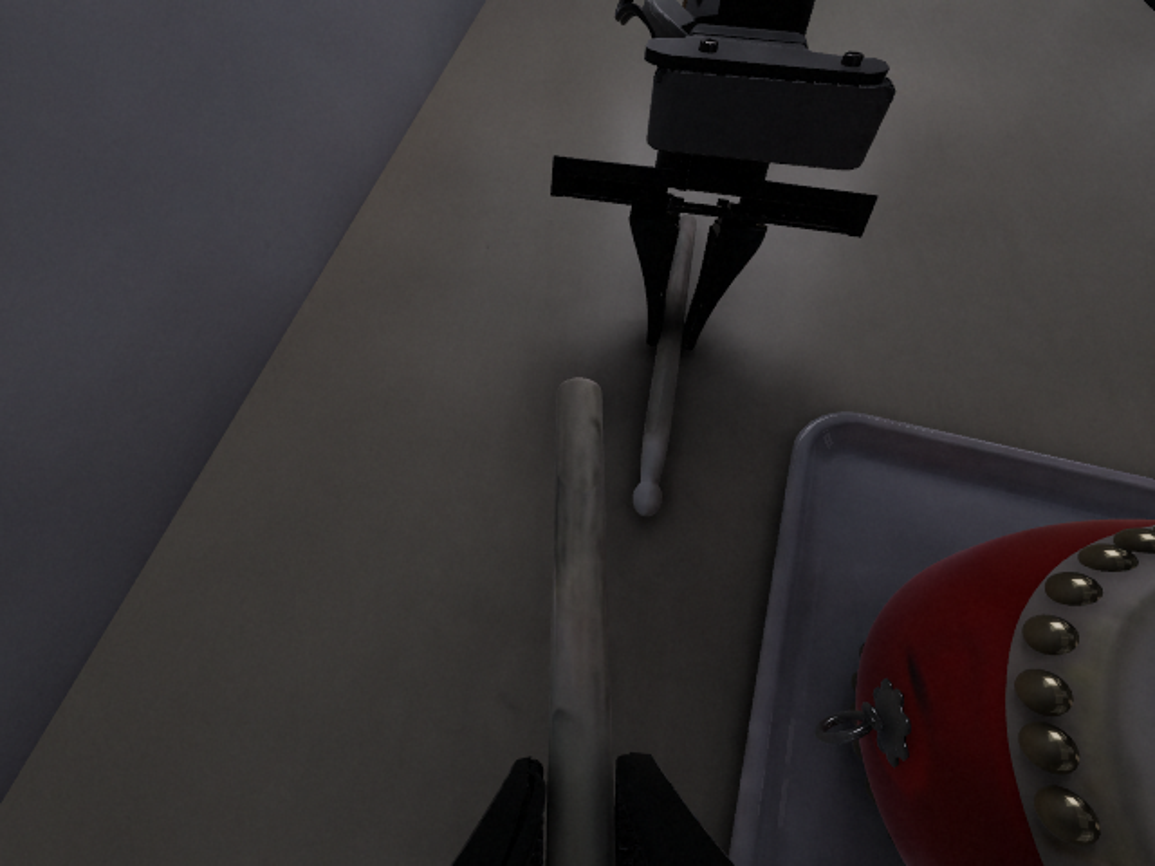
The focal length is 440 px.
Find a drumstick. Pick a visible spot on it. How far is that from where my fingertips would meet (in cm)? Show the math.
Where the fingertips would meet: at (580, 801), depth ≈ 9.7 cm
Drumstick: at (572, 709), depth ≈ 9.6 cm
Forward = object depth - fingertip depth = 9.6 - 9.7 = -0.1 cm
Right of the fingertips ≈ -0.2 cm
Down from the fingertips ≈ -2.1 cm
Distance = √(forward² + right² + down²) = √((-0.1)² + (-0.2)² + (-2.1)²) = 2.1 cm
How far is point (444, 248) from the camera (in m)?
0.348
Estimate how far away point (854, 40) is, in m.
0.443
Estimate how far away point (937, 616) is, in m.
0.126
